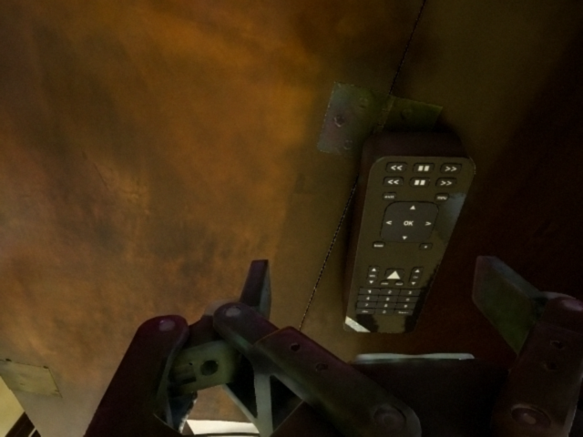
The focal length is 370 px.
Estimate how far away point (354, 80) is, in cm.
19.4
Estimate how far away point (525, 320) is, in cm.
12.0
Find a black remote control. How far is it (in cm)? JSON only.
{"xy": [393, 289], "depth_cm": 25.8}
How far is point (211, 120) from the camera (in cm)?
21.5
